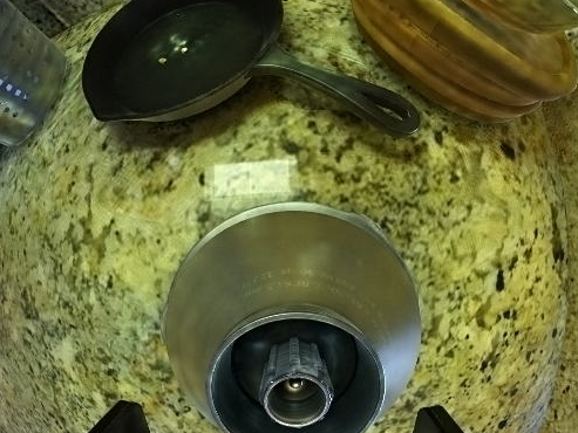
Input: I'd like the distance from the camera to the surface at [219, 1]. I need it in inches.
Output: 7.0 inches
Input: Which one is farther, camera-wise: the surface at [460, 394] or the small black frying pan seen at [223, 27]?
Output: the small black frying pan seen at [223, 27]
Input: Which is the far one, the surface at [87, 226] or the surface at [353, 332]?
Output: the surface at [87, 226]
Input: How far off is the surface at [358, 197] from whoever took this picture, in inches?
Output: 6.3 inches
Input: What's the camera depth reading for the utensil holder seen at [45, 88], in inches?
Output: 6.1 inches
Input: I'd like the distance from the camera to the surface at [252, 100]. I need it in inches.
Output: 6.7 inches
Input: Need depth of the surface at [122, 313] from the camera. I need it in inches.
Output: 6.0 inches
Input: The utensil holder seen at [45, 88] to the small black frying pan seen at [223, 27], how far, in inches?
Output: 6.9 inches
